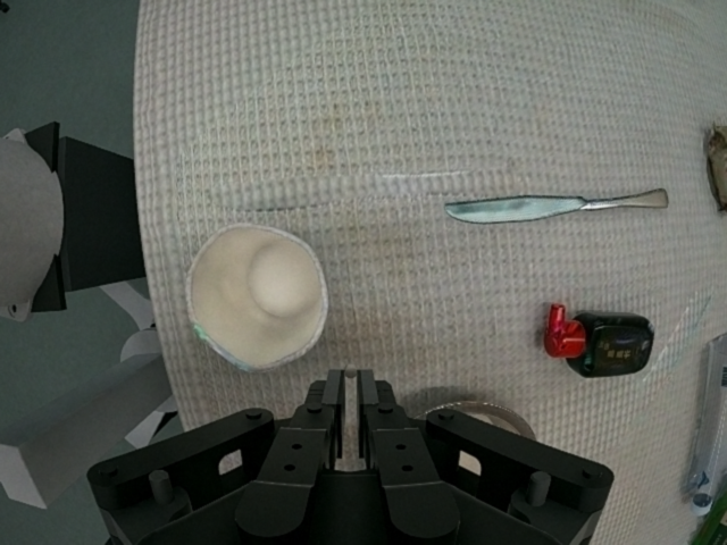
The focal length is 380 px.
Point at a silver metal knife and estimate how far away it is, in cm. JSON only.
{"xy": [519, 212], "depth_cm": 25.8}
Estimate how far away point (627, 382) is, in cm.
27.6
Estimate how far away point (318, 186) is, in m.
0.255
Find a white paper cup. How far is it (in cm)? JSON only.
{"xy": [269, 291], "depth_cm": 25.5}
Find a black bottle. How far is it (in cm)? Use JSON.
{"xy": [599, 358], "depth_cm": 23.7}
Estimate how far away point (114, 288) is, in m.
0.770
